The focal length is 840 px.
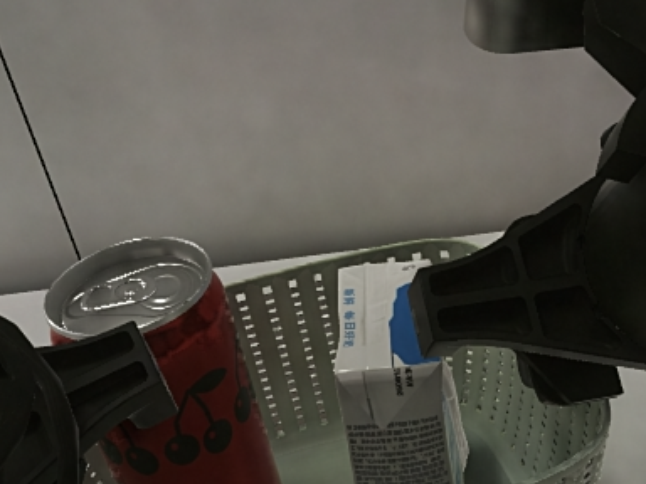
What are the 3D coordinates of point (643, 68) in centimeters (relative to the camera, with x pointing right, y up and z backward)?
(7.3, 4.0, -19.1)

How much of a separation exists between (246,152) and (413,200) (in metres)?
0.107

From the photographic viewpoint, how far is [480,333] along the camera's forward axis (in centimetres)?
21.0

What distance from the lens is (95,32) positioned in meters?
0.485

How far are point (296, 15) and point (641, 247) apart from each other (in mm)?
324

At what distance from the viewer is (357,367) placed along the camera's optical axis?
28.2 cm

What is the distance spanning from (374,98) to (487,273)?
28.9 centimetres

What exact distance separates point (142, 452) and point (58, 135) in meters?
0.299

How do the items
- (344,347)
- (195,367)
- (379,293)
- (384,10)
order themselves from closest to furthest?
1. (195,367)
2. (344,347)
3. (379,293)
4. (384,10)

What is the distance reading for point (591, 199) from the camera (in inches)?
8.84

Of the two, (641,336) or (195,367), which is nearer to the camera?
(641,336)

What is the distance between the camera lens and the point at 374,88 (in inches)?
19.35

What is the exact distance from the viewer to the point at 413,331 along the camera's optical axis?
289 mm

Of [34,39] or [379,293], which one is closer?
[379,293]

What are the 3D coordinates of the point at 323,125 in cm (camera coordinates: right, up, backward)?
(0.1, 6.9, -50.6)

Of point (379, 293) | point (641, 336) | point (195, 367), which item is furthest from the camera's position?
point (379, 293)

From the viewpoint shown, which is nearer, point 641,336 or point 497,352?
point 641,336

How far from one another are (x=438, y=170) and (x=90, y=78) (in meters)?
0.211

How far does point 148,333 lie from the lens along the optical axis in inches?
9.93

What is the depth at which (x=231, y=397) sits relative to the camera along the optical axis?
0.279 meters

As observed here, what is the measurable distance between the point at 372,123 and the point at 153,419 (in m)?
0.322

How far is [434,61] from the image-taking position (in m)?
0.481

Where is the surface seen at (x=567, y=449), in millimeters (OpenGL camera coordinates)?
(94, -80, -315)
